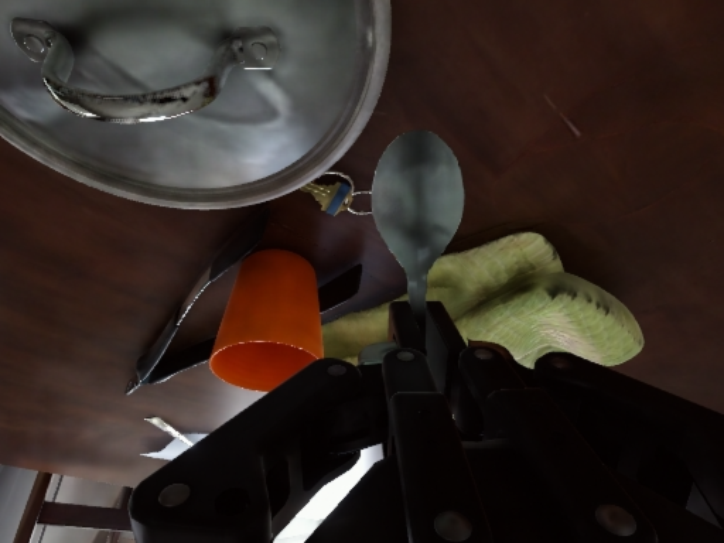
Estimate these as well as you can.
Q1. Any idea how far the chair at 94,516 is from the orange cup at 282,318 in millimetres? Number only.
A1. 914

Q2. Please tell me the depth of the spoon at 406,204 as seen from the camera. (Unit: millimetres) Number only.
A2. 163

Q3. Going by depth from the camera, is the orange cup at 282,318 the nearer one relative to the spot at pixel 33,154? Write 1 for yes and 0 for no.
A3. 0

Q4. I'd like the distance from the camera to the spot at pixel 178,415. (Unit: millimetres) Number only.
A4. 617

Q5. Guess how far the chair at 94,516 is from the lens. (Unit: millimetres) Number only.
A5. 954

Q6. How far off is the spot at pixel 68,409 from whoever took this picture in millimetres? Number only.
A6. 597

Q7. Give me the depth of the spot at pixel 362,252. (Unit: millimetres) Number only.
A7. 365

